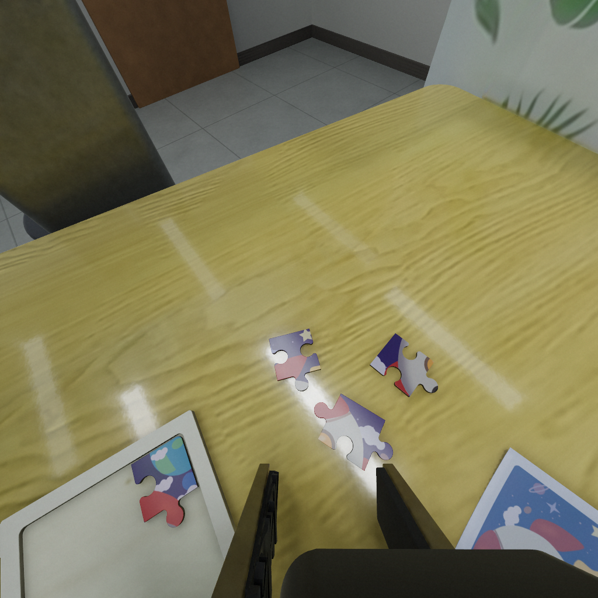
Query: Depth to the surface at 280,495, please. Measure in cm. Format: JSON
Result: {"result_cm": 14.3}
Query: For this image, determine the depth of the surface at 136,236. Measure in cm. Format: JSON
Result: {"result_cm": 24.3}
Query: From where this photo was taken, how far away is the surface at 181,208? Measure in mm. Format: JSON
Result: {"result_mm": 258}
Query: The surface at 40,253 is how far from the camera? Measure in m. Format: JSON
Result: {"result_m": 0.239}
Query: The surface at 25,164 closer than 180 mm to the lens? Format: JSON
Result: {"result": false}
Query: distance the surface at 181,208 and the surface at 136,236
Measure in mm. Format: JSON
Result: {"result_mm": 50}
